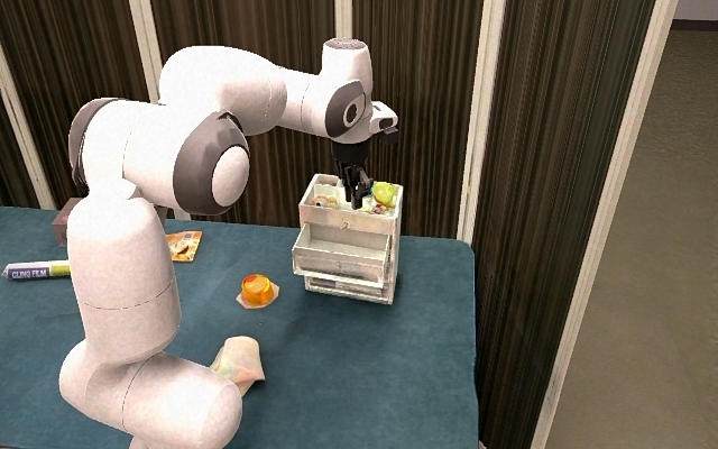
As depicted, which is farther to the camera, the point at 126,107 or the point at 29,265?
the point at 29,265

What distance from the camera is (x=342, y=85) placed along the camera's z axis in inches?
40.69

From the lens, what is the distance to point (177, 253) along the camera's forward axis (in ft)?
5.22

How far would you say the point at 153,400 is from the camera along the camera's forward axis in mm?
785

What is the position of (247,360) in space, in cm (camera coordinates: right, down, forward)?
(-22.7, 27.8, 130.3)

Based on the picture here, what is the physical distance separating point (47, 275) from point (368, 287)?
2.526 ft

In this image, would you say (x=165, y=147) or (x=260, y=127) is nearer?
(x=165, y=147)

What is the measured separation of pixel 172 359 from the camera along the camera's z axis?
2.729 ft

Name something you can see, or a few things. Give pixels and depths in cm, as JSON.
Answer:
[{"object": "orange jelly", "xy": [251, 292], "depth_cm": 144.9}]

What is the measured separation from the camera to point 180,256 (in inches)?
62.52

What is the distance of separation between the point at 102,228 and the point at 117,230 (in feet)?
0.05

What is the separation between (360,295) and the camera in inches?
58.01

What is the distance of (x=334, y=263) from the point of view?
1.32m

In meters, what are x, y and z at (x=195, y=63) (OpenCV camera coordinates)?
(-0.185, -0.183, 0.727)

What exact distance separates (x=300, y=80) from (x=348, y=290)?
1.946 ft

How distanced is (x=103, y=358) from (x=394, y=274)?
776mm

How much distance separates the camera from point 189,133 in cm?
67.5

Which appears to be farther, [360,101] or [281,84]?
[360,101]
